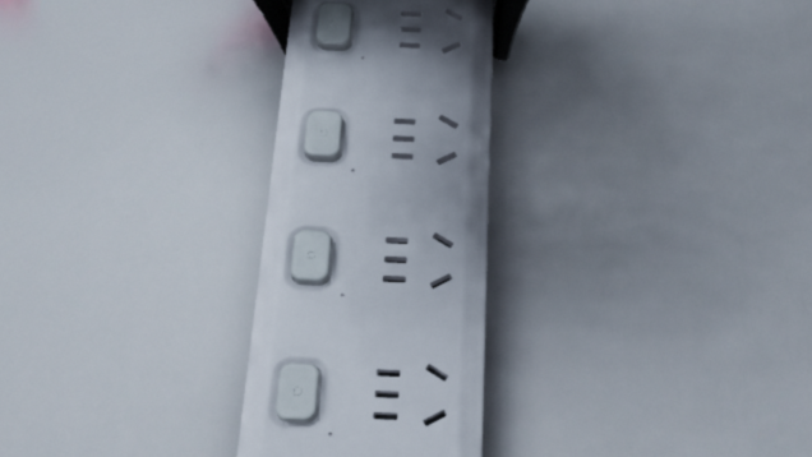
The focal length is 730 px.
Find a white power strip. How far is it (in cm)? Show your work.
Location: (386, 78)
Edge pixels: (252, 328), (485, 334)
Size in pixels = √((485 - 252)² + (334 - 328)²) = 233 px
Real size ≈ 7.0 cm
Depth = focal length · real size / size in pixels = 730 · 7.0 / 233 = 21.9 cm
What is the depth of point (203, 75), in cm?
27.4
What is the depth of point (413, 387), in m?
0.213
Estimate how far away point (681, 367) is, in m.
0.247
